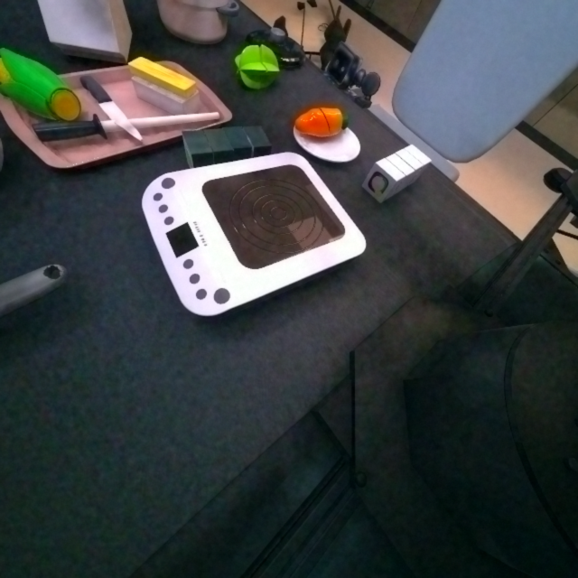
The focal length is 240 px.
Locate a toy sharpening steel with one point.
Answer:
[46,135]

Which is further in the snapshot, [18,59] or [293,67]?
[293,67]

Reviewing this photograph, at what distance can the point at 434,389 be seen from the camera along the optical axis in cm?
14.8

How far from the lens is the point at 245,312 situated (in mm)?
215

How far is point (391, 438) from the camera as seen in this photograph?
0.16 m

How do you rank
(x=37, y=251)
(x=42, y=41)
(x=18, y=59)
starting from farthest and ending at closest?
(x=42, y=41)
(x=18, y=59)
(x=37, y=251)

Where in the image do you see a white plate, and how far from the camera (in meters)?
(333,153), 0.341 meters

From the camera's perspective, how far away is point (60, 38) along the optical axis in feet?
0.94

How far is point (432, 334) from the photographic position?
0.20 metres

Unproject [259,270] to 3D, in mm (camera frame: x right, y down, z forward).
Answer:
(-25, -16, 198)

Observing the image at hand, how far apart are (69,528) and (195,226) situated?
0.690 ft

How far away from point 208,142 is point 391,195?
0.787ft

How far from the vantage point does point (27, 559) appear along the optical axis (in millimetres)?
129

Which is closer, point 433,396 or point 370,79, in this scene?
point 433,396

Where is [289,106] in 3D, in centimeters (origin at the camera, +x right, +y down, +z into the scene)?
(0.1, -29.2, 37.6)

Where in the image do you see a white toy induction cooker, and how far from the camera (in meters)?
(209,237), 0.202 meters

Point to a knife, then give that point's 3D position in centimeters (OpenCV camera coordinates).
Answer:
[98, 90], at (-22.1, -23.0, 27.4)

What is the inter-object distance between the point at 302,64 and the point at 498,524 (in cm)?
62.7

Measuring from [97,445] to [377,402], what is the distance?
0.19 metres

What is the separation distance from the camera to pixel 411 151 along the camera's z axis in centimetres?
32.2

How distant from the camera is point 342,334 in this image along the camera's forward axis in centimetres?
22.5
